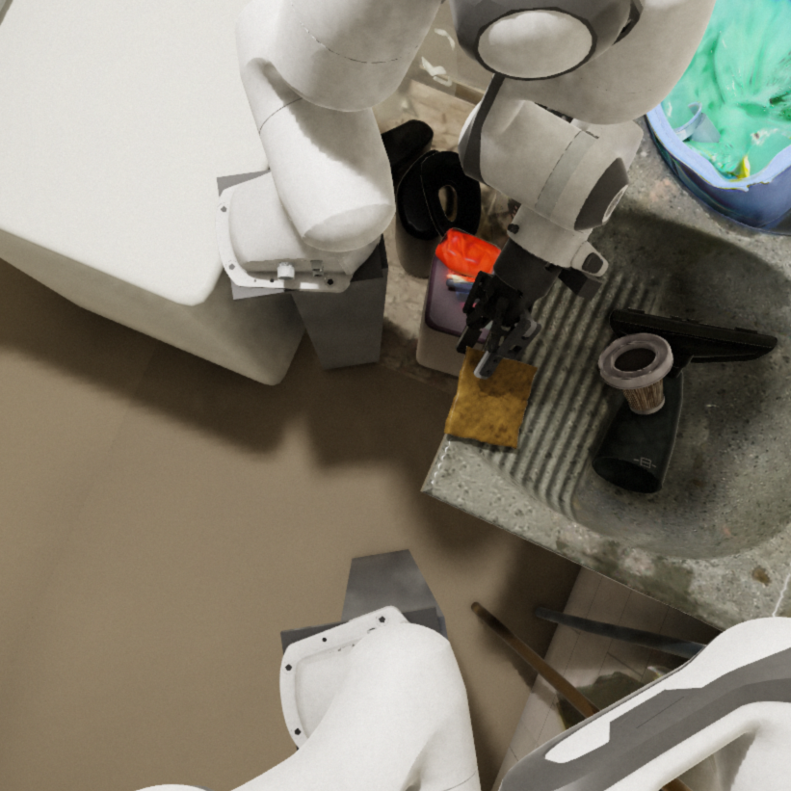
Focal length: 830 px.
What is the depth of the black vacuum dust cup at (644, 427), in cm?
116.4
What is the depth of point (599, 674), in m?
1.62
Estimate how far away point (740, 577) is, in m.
1.09
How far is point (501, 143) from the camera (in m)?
0.85
